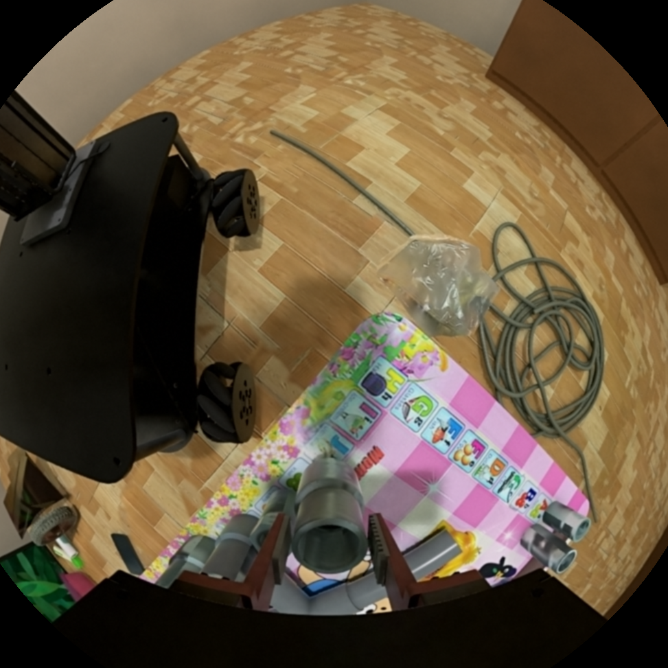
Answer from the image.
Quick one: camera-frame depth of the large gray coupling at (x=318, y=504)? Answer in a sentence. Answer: The large gray coupling at (x=318, y=504) sits 12.4 cm from the camera.
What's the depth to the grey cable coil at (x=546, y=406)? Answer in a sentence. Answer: The grey cable coil at (x=546, y=406) is at a depth of 50.7 cm.
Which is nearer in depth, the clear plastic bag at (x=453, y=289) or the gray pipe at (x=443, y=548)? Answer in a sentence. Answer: Measured from the camera, the closer of the clear plastic bag at (x=453, y=289) and the gray pipe at (x=443, y=548) is the gray pipe.
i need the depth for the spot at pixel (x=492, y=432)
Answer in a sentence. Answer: The depth of the spot at pixel (x=492, y=432) is 23.0 cm.
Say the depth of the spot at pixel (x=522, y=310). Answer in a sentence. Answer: The z-distance from the camera to the spot at pixel (x=522, y=310) is 57.8 cm.
